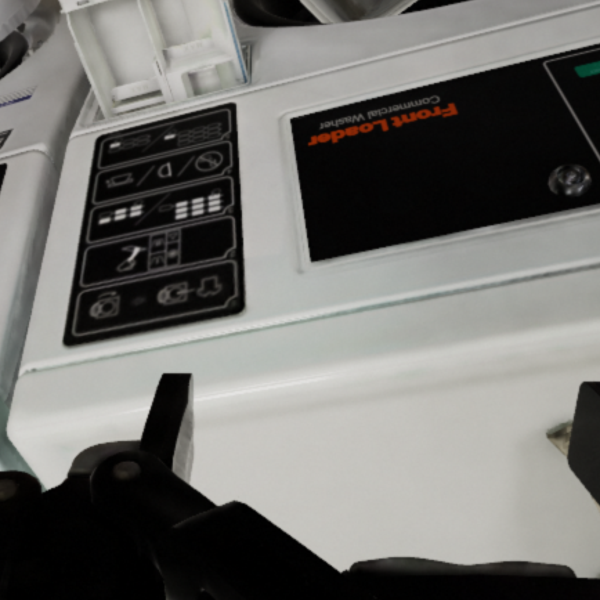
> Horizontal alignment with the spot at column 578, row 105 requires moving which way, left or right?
right
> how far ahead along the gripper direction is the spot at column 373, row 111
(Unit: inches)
about 12.4 in
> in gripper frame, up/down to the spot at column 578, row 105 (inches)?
2.0 in up
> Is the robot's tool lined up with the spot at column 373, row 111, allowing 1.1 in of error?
no
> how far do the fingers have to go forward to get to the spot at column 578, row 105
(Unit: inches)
about 10.7 in
